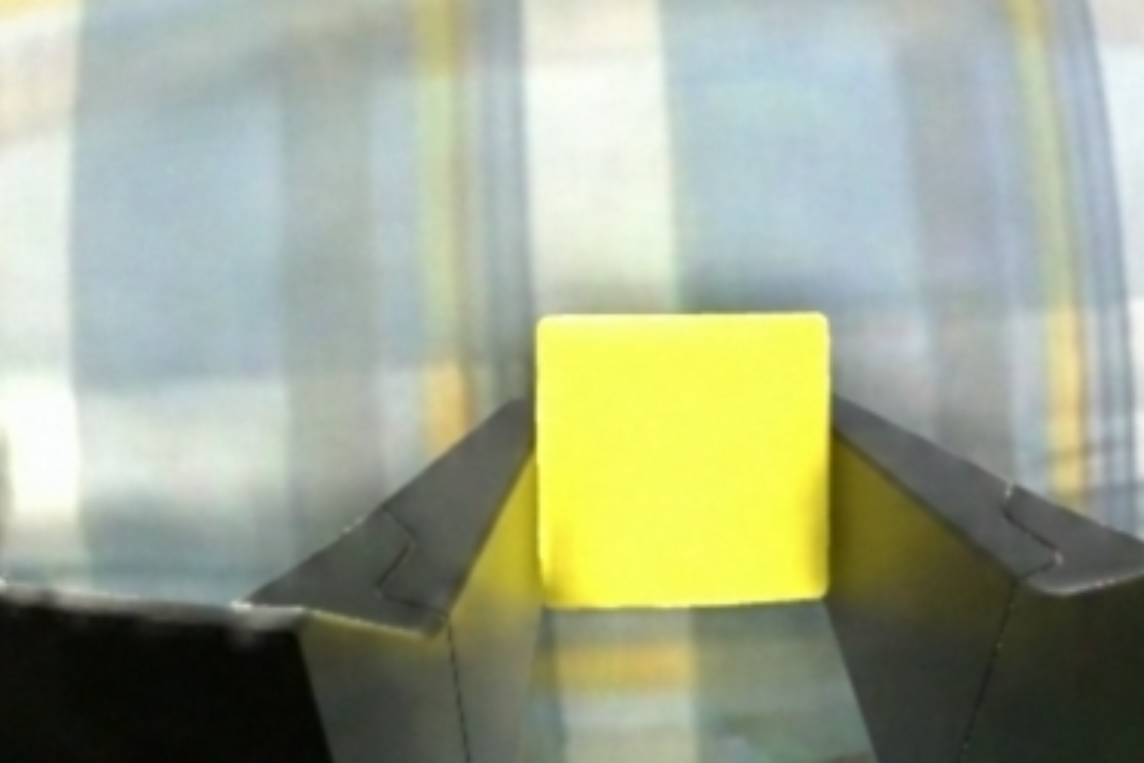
(1) How wide do my fingers need to spread to hold the yellow cube at [736, 453] (centimeters)?
Solution: Roughly 3.0 centimetres
(2) Looking at this photo, what's the depth of the yellow cube at [736, 453] (centimeters)?
Solution: Roughly 9.2 centimetres
